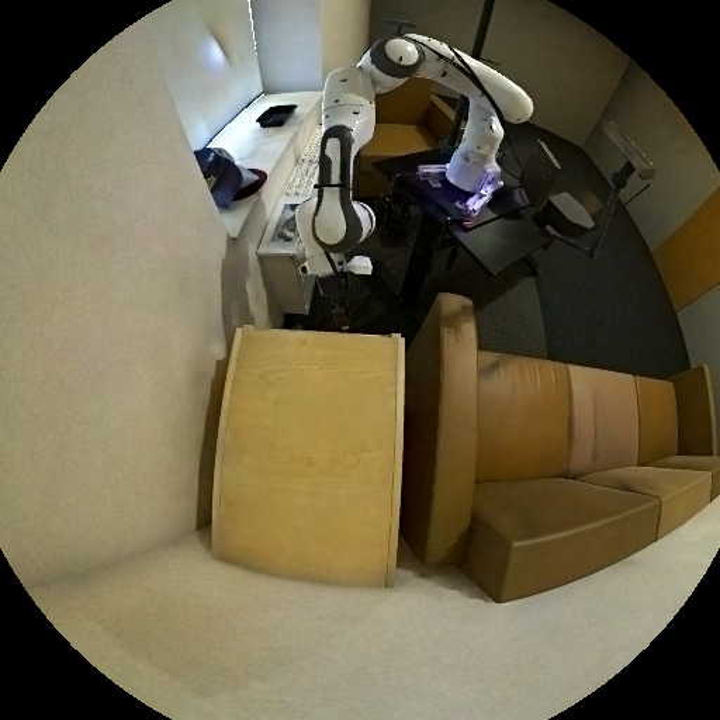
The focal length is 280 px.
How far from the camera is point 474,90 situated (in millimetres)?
403

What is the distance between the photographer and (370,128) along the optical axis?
1.403ft

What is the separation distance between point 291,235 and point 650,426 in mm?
1931

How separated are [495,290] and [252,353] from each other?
1.517 metres

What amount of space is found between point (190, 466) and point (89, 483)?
0.328 metres

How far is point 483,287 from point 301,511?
157.3 centimetres

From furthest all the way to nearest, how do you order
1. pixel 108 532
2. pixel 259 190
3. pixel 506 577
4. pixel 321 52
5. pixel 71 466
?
pixel 321 52, pixel 259 190, pixel 506 577, pixel 108 532, pixel 71 466

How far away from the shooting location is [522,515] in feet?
1.567

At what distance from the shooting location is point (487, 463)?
0.830m

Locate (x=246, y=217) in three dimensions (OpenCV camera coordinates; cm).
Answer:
(-32.6, -41.0, 68.8)

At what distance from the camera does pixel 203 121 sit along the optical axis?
0.703 meters

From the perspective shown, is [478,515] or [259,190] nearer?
[478,515]

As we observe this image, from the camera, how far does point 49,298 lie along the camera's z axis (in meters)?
0.182

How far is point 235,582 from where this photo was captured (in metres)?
0.366

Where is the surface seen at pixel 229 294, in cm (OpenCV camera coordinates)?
(-36.9, -18.5, 72.0)

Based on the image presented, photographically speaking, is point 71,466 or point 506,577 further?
point 506,577

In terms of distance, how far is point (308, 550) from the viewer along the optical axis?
1.535 feet

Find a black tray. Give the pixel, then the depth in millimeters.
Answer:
(276, 116), 932 millimeters
